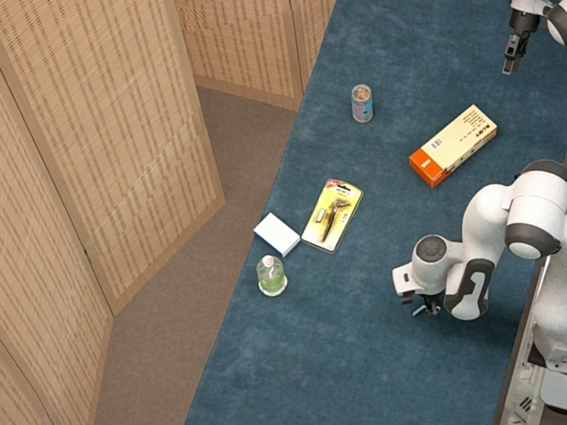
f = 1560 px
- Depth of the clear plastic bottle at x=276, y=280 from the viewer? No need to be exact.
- 13 ft
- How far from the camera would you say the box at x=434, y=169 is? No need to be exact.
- 13 ft
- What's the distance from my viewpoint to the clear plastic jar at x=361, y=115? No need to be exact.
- 13 ft
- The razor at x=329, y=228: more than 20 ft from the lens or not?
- No
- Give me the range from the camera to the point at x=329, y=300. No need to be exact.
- 13 ft
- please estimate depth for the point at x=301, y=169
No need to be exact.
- 13 ft
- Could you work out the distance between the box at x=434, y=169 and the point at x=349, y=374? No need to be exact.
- 2 ft
